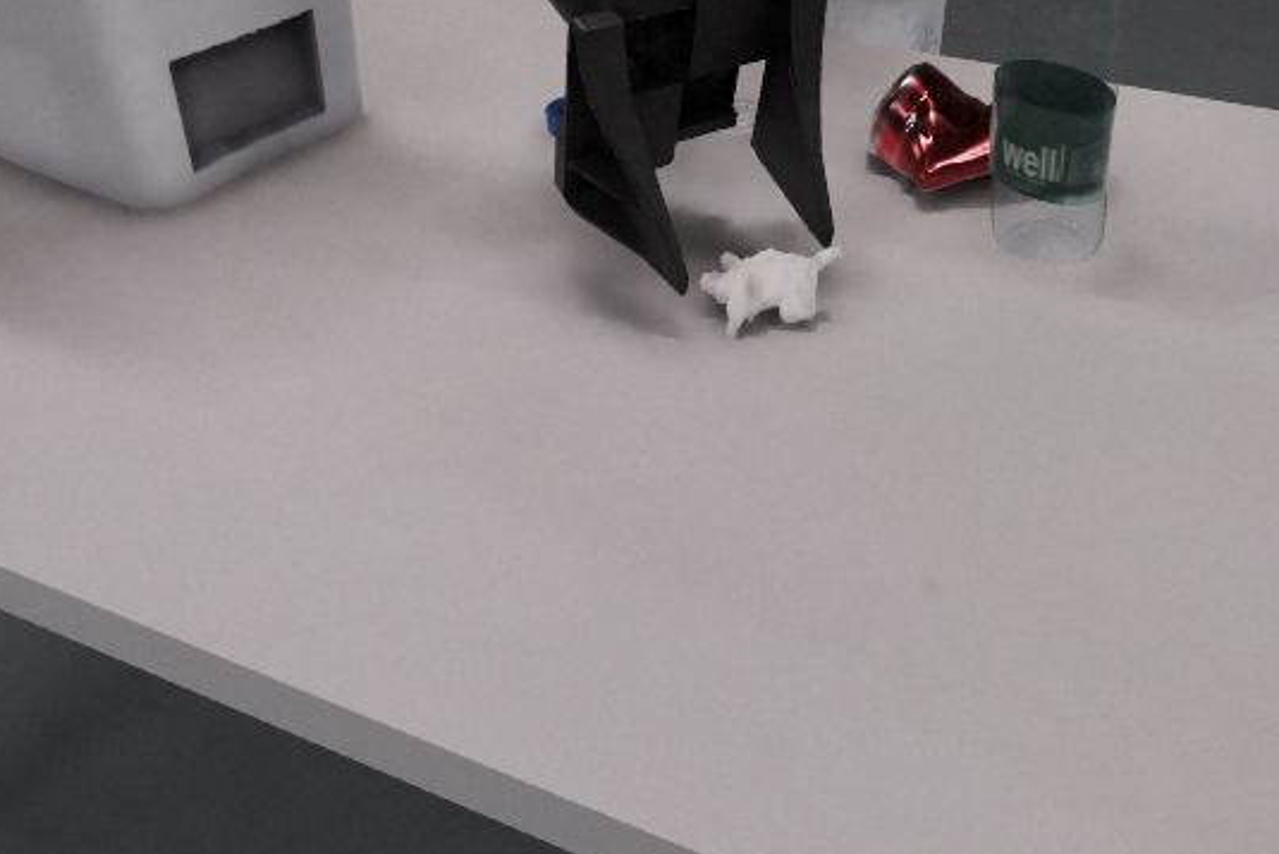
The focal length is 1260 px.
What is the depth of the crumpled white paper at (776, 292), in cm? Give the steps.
Physical size: about 3.3 cm
Opposite edges: (766, 251), (784, 322)
Size in pixels = sqrt((784 - 766)^2 + (322 - 251)^2) = 73 px
Depth = focal length * physical size / size in pixels = 1260 * 3.3 / 73 = 57.0 cm
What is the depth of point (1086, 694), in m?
0.39
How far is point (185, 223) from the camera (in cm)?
64.0
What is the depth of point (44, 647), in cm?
137.5
